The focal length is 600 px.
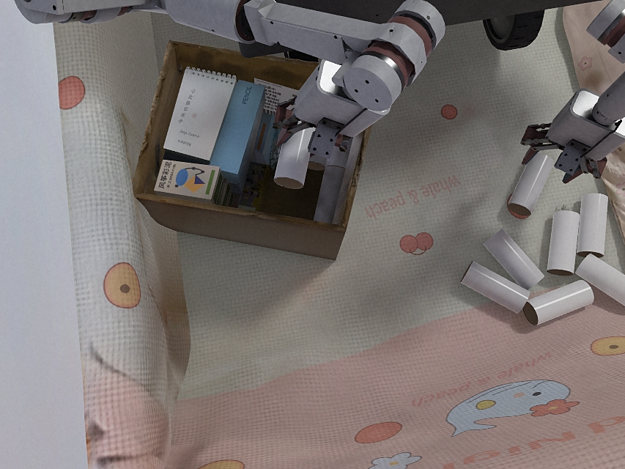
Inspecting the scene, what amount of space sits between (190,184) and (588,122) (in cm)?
54.0

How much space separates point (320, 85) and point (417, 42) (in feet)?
0.51

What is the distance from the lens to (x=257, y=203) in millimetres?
981

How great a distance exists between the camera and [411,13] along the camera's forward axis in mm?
497

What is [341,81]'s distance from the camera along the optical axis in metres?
0.50

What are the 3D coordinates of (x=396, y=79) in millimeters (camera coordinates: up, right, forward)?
(124, 67, 476)

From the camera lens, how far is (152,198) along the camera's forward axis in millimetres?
823

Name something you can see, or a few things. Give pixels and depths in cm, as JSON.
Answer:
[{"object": "white paper tube", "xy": [500, 293], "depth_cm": 94.6}, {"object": "light blue box", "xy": [227, 146], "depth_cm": 88.7}, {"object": "white spiral notebook", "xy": [190, 108], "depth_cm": 89.4}]

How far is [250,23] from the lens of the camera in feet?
1.84

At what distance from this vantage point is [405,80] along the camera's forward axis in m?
0.49

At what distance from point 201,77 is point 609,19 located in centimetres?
55.7

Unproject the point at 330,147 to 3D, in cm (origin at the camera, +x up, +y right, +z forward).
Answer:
(10.1, 2.0, 69.6)

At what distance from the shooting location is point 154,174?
0.90 metres

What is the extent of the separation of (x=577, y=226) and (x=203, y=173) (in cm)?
61.2

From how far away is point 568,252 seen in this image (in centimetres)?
96.5

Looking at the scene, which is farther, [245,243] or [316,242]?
[245,243]

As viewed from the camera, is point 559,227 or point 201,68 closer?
point 201,68

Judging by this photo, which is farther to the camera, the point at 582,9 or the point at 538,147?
the point at 582,9
